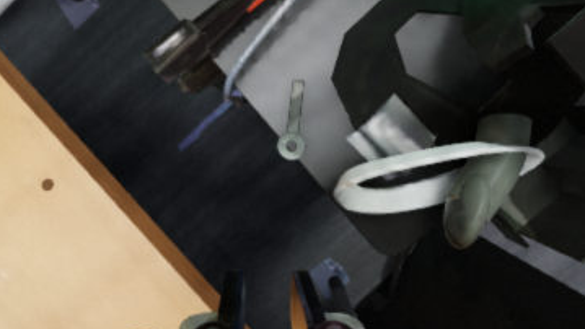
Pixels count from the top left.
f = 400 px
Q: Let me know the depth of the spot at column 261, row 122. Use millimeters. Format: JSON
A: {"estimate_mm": 1109}
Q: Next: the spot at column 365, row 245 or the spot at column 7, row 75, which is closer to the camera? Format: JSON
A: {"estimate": "spot at column 7, row 75"}
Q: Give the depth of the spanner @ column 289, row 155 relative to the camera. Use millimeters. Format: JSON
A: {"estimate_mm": 272}
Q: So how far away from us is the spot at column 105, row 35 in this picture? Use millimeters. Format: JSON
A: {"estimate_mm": 1071}
